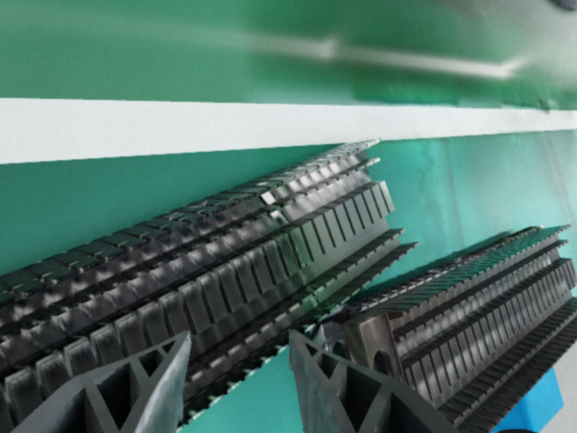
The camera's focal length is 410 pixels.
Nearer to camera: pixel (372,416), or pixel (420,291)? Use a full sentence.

Of pixel (372,416) and pixel (420,291), nearest the camera position is pixel (372,416).

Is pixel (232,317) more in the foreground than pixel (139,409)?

No

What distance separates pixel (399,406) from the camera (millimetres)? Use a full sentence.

The depth at pixel (399,406) is 75 mm.

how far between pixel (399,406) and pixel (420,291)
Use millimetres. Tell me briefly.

Straight-line distance, pixel (399,406) to pixel (420,291): 339 mm.

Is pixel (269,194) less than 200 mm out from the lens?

No

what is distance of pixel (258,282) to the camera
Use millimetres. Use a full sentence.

The distance from the camera to pixel (258,282) is 315 mm.

